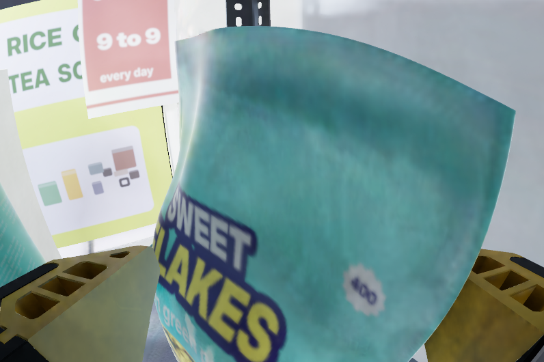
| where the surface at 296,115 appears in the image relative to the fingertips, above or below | Above. |
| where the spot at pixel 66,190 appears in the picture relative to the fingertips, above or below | Above. |
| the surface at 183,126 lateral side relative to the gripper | Left. |
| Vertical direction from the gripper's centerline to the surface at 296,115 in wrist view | Up. |
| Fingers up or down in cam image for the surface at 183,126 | Up. |
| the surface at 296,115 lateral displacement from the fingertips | 0.4 cm right. |
